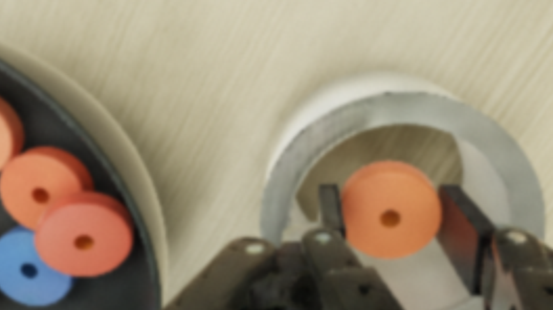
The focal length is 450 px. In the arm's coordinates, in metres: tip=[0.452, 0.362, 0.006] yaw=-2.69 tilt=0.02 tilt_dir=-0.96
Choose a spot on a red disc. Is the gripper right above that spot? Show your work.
Red disc: pixel (97, 229)
Spot straight below the gripper: (372, 177)
Error right in the picture: about -0.113 m
Error up in the picture: about -0.012 m
Picture right, in the arm's axes = (cos(yaw), sin(yaw)) = (cos(-2.69), sin(-2.69)) = (-0.900, -0.436)
Picture up, in the arm's axes = (-sin(yaw), cos(yaw)) = (0.436, -0.900)
Move = error right * picture right + error up * picture up = -0.113 * (-0.900, -0.436) + (-0.012) * (0.436, -0.900) = (0.096, 0.060) m
Goal = tip + move = (0.452, 0.362) + (0.096, 0.060) = (0.548, 0.422) m
Length of the move = sqrt(0.096^2 + 0.060^2) = 0.113 m
Lined up (within 0.02 m)? 0.113 >= 0.02, so no
